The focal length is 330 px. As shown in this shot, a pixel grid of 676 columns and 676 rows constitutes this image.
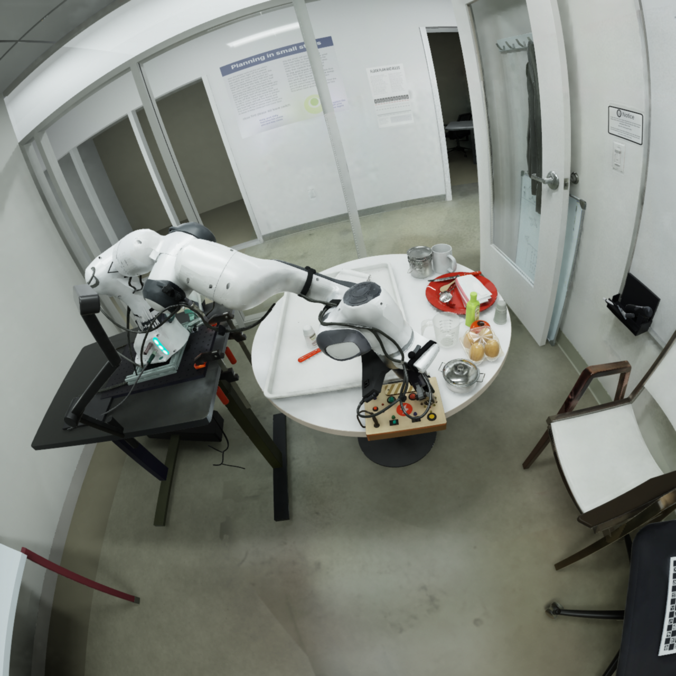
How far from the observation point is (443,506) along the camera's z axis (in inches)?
49.32

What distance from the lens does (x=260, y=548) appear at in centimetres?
126.8

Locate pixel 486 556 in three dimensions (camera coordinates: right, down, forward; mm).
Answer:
(590, 873, 1032)

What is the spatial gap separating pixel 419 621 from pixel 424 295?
124.9cm

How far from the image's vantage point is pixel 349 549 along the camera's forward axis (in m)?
1.201

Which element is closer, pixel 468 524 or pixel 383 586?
pixel 383 586

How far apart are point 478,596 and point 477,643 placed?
199 millimetres

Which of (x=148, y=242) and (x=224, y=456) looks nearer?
(x=148, y=242)

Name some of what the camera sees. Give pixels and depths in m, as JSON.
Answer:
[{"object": "clear plastic container", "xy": [444, 321], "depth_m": 0.960}, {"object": "white mug", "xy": [442, 254], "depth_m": 1.183}, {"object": "chair", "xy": [634, 481], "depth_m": 0.728}]

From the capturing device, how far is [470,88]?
5.066ft

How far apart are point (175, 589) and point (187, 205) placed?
224.5cm

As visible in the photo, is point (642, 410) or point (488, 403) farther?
point (488, 403)

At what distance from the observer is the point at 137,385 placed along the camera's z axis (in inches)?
37.60

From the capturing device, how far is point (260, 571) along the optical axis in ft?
3.871

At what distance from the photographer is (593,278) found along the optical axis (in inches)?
49.91

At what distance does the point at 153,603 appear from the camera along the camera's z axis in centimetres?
106.8

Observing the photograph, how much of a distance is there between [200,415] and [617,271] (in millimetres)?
1690

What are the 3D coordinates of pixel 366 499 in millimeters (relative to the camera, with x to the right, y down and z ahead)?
(129, 723, 1366)
